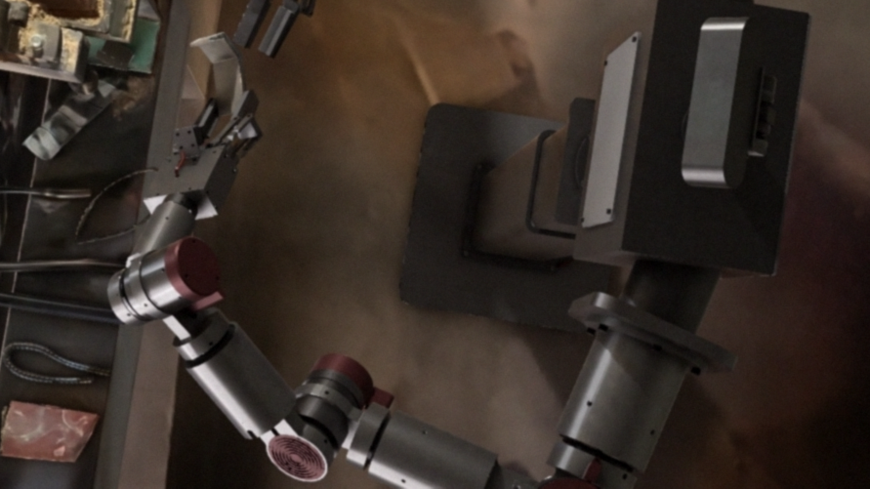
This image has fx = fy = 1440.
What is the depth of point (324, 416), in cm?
158.0
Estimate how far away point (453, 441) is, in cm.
158.0
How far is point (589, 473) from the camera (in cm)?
145.0
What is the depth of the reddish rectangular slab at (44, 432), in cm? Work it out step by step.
True size ≈ 12.3 cm
Edge pixels: (2, 427), (89, 438)
Size in the image = sqrt((89 - 2)^2 + (438 - 427)^2) = 88 px
Depth = focal length * true size / size in the image = 1440 * 12.3 / 88 = 201.3 cm
